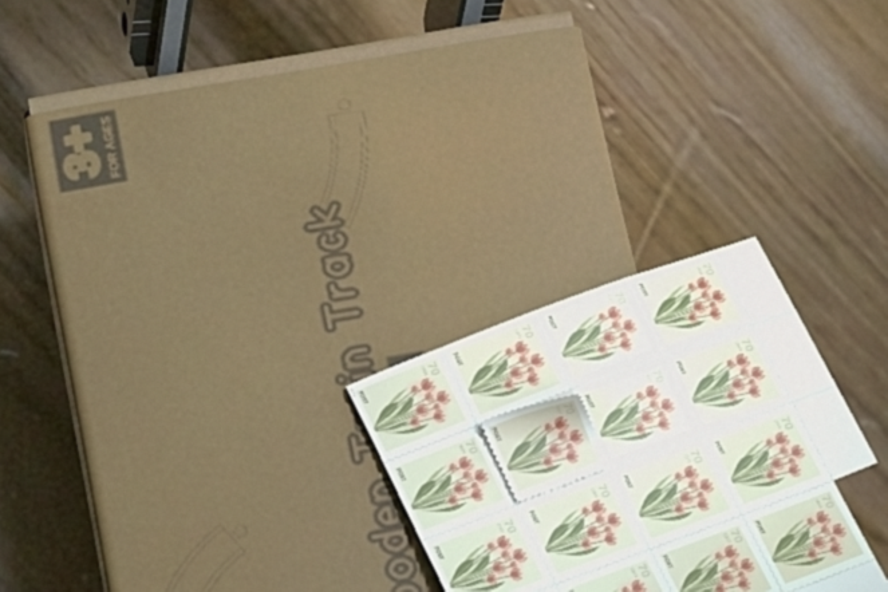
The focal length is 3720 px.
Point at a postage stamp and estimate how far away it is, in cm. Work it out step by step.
Pixel: (555, 454)
Edges: (498, 461), (591, 426)
Span in pixels = sqrt((591 - 498)^2 + (461 - 426)^2) = 99 px
True span ≈ 2.4 cm
Distance from the camera = focal length * true span / span in pixels = 3720 * 2.4 / 99 = 90.2 cm
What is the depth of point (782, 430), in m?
0.91
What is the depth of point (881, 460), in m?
1.03
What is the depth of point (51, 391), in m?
0.98
